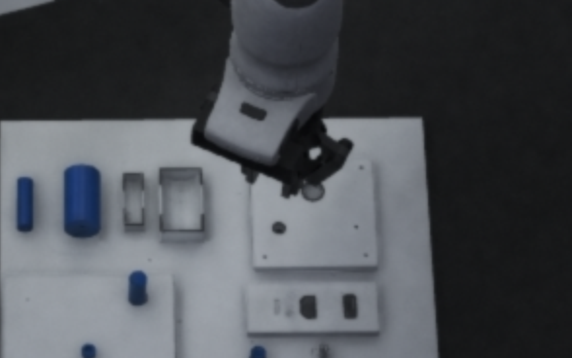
In this picture, how far from the camera is the large blue cylinder at (76, 211) in centimeters? Roughly is fine. Write numbers in words.

three hundred forty-four centimetres

Find out if pixel (302, 129) is farther than 680 centimetres from the camera
(Y/N)

N

Depth of pixel (143, 279) from the viewer in centimeters? Roughly is fine. Write numbers in words.

three hundred thirty-nine centimetres

Range to pixel (111, 156) in centimeters? Roughly is fine. Write numbers in words.

three hundred fifty-one centimetres

Measure the straight-line distance from pixel (111, 156) to the thin blue rod at (22, 213). (Unit: centimeters) Roughly is fine. Write numbers in words.

eleven centimetres

200 centimetres — is the thin blue rod at (22, 213) closer than that to the camera? (Y/N)

N

Report the depth value at pixel (351, 179). (Unit: centimeters) Roughly is fine. Write numbers in words.

three hundred fifty centimetres

